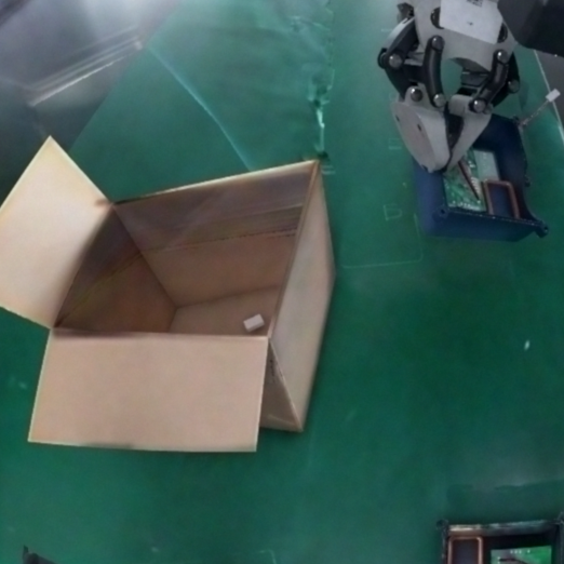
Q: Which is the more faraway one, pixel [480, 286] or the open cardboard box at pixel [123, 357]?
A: Pixel [480, 286] is deeper.
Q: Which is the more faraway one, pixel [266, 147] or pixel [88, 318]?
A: Pixel [266, 147] is deeper.
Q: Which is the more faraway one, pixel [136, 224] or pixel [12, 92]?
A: Pixel [12, 92] is deeper.
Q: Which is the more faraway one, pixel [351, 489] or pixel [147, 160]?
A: Pixel [147, 160] is deeper.
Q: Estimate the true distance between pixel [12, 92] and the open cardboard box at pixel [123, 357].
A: About 77.8 cm, straight-line.
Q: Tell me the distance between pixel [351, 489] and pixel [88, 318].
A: 22.6 cm or so.
